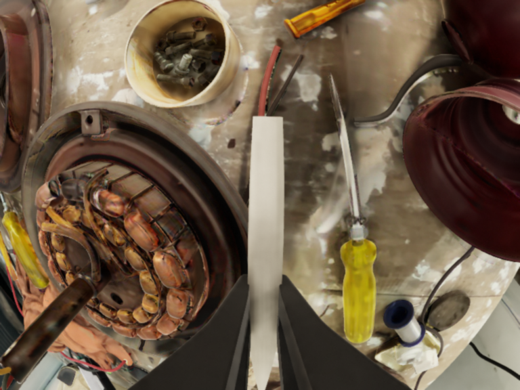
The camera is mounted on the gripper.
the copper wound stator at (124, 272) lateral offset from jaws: 8 cm left
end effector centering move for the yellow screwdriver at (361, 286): 7 cm right, 5 cm down
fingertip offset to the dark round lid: 17 cm right, 10 cm down, 5 cm forward
